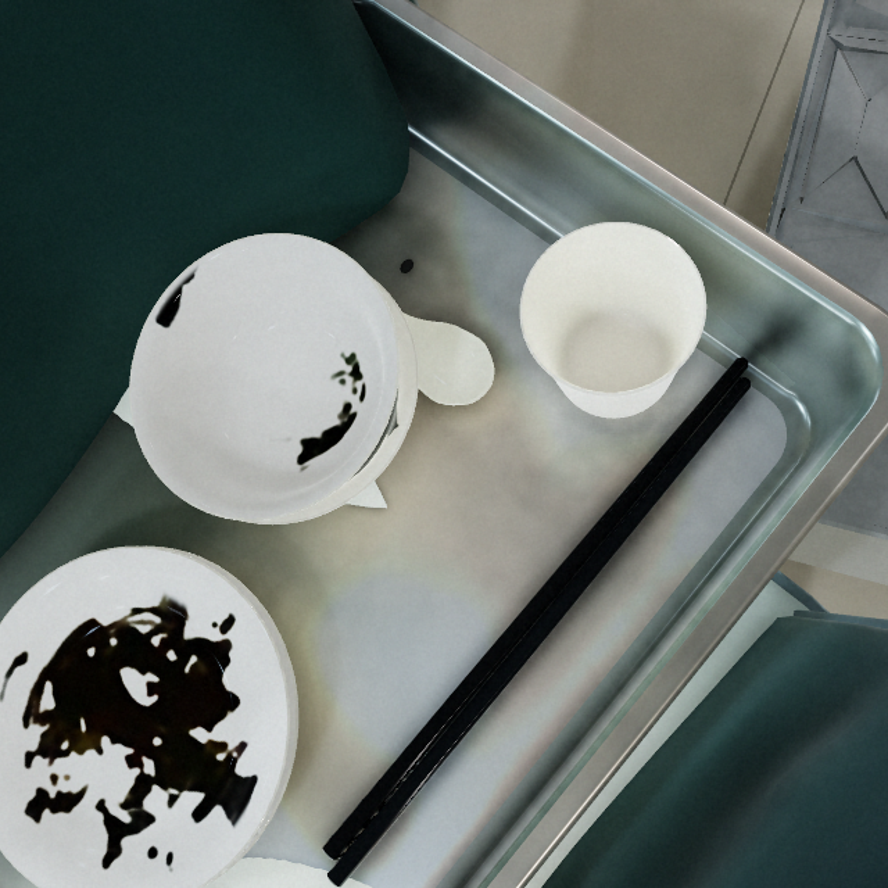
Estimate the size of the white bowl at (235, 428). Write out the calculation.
Physical size ~ 11.7 cm
Opposite edges: (198, 509), (330, 245)
Apparent size = sqrt((330 - 198)**2 + (509 - 245)**2) = 295 px
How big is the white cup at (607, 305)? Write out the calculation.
Physical size ~ 6.8 cm
Opposite edges: (549, 247), (675, 373)
Apparent size = sqrt((675 - 549)**2 + (373 - 247)**2) = 178 px
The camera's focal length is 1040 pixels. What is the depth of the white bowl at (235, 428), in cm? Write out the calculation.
Distance from the camera = focal length * physical size / apparent size = 1040 * 11.7 / 295 = 41.2 cm
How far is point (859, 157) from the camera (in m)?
0.649
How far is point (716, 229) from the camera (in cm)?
39.3
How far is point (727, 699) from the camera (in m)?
0.385
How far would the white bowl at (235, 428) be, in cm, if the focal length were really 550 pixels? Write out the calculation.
Distance from the camera = focal length * physical size / apparent size = 550 * 11.7 / 295 = 21.8 cm
